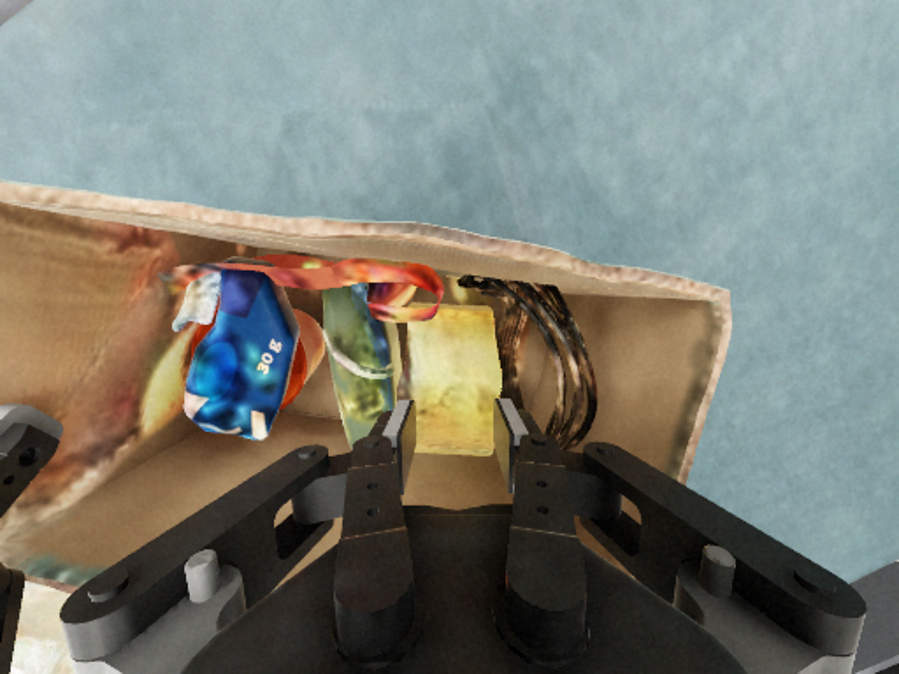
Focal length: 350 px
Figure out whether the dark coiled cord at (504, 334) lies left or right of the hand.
Right

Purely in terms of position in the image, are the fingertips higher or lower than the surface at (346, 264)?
Lower

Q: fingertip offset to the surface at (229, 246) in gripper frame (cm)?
13.7 centimetres to the left, 7.9 centimetres up, 8.0 centimetres forward

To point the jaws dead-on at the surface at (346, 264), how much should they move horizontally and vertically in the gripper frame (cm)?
5.1 centimetres to the left, 6.8 centimetres up

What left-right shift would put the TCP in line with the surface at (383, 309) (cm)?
3.6 centimetres to the left

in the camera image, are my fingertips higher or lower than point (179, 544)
Higher

